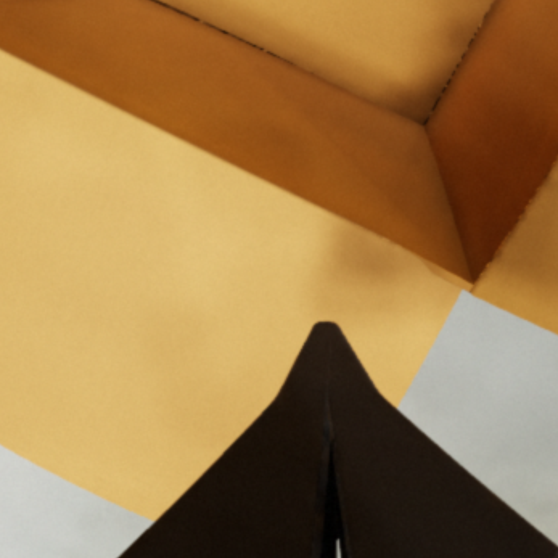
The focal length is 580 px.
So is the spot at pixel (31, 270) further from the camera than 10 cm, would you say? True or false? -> true
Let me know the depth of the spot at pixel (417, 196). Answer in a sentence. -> The spot at pixel (417, 196) is at a depth of 28.5 cm.
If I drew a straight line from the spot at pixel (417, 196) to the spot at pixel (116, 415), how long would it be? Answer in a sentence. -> The Euclidean distance from the spot at pixel (417, 196) to the spot at pixel (116, 415) measures 17.9 cm.
